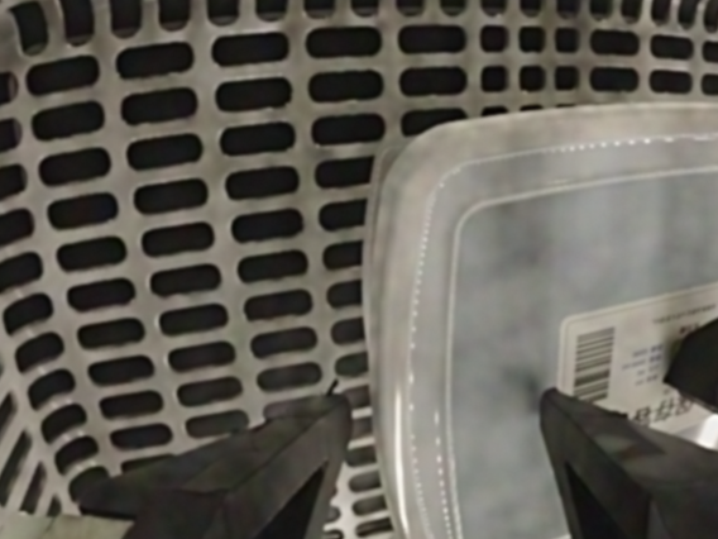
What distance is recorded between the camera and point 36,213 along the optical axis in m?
0.179

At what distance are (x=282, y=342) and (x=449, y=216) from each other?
11.4cm

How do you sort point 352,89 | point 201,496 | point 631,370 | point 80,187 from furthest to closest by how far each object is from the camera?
point 352,89 → point 80,187 → point 631,370 → point 201,496

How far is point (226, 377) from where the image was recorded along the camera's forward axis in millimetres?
226

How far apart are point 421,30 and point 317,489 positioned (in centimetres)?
14.9

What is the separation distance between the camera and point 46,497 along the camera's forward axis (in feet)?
0.602

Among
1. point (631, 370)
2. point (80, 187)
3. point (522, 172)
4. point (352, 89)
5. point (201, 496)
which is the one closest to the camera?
point (201, 496)

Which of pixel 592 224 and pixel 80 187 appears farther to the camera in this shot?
pixel 80 187

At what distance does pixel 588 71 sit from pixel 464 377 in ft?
0.430

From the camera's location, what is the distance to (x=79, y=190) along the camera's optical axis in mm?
180

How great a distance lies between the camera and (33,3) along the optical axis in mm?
164

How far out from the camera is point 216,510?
3.28 inches

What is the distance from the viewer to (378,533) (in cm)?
26.1

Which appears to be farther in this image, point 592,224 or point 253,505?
point 592,224

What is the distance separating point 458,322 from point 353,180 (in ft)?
0.288

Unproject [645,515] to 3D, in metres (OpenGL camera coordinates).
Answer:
(0.041, -0.036, -0.077)

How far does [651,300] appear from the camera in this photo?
0.500 ft

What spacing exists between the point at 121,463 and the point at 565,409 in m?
0.179

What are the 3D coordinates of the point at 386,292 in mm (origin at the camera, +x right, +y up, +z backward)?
(6, -5, -130)

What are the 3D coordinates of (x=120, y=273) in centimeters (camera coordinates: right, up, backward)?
(-7.8, -0.1, -19.2)

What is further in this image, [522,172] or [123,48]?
[123,48]

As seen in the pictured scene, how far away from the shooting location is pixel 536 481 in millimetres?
165

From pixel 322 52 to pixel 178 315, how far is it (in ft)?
0.336
